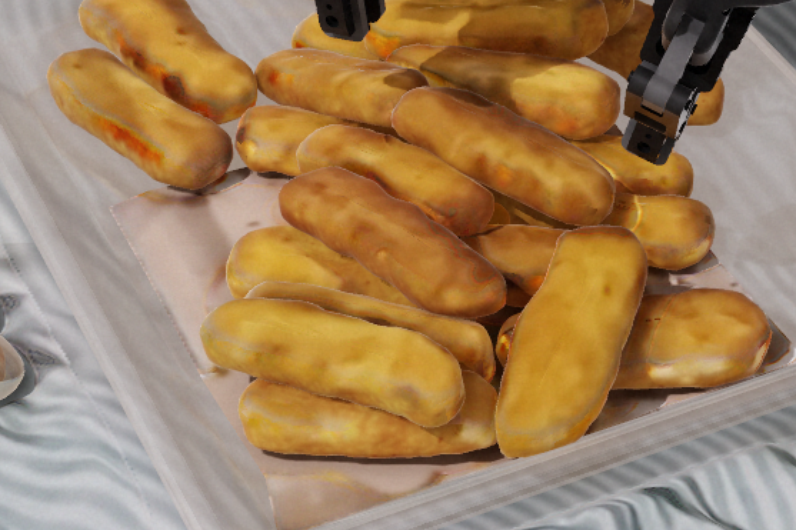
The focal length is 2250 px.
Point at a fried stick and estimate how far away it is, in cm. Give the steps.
Position in the image: (492, 150)
Edge pixels: (400, 98), (613, 204)
Span in the image = sqrt((613 - 400)^2 + (204 - 98)^2) = 238 px
Actual span ≈ 11.0 cm
Distance = focal length * actual span / span in the image = 2250 * 11.0 / 238 = 104.0 cm
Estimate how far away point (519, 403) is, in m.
0.946
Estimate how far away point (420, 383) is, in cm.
92.7
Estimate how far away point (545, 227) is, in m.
1.037
